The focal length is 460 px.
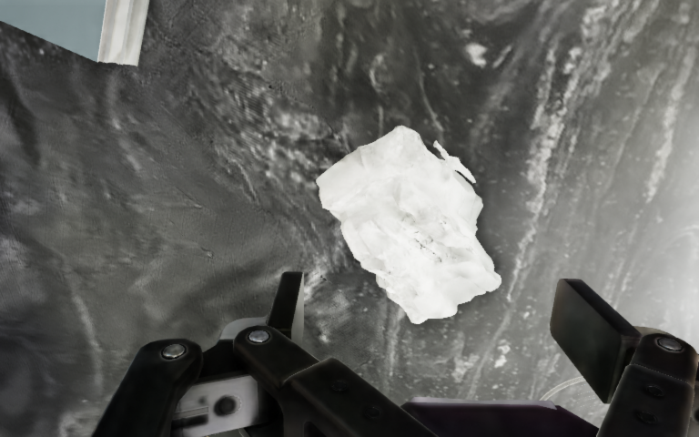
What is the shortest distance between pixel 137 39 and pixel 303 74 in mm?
98

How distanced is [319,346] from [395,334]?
0.05 meters

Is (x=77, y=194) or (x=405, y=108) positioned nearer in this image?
(x=405, y=108)

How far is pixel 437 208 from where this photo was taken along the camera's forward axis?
20.8cm

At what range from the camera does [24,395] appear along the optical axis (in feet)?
1.26

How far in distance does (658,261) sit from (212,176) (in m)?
0.25

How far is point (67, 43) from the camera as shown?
0.24 metres

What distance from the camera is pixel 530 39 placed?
0.22 m

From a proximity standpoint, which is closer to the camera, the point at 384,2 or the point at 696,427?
the point at 696,427

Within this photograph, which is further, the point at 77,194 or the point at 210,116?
the point at 77,194

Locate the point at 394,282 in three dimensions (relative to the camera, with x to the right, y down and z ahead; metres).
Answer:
(0.023, 0.033, 0.234)

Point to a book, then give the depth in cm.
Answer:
(116, 49), 25.0 cm

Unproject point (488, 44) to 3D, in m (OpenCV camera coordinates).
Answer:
(0.068, -0.085, 0.225)

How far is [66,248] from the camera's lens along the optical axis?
1.063 ft

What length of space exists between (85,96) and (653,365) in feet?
1.02

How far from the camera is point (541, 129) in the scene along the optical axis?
231 millimetres

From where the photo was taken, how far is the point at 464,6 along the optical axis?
22.2 centimetres

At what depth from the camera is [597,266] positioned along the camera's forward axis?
0.25m
